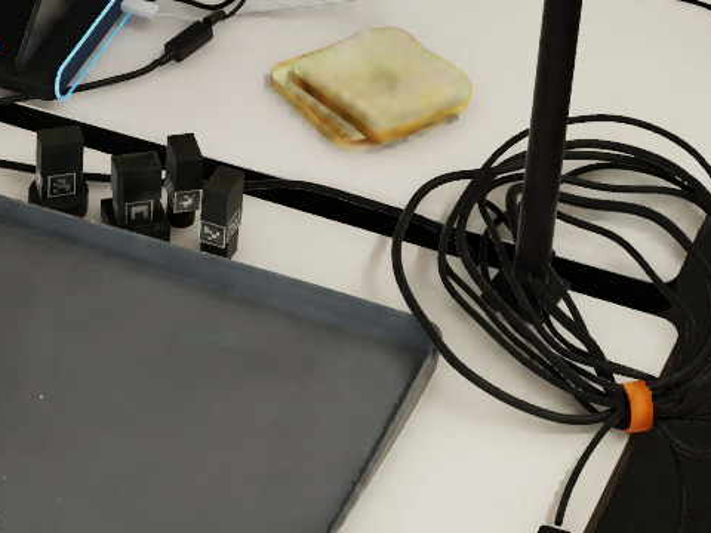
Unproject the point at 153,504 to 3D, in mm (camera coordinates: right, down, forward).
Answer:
(-130, 153, 2125)

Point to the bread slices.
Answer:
(409, 98)

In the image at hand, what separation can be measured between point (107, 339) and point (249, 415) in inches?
4.73

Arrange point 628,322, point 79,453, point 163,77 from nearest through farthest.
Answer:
point 79,453 → point 628,322 → point 163,77

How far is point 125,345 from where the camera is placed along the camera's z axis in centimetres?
224.1

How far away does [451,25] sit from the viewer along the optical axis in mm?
2537

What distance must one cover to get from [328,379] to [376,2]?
0.432 meters

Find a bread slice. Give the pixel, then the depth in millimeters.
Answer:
(325, 126), 2412 millimeters

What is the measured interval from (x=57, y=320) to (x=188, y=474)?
0.572ft

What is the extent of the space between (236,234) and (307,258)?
0.177ft

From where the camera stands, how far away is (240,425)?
2188mm

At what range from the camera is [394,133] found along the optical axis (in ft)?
7.876

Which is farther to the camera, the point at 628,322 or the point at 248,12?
the point at 248,12

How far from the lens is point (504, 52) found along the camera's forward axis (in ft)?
8.251

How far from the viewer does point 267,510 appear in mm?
2128

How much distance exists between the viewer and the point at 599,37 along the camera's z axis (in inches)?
99.92

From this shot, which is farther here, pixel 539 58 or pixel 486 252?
pixel 486 252

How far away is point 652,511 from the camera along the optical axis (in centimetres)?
322.8

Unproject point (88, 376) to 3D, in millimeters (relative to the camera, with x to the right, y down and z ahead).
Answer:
(-179, 74, 2214)
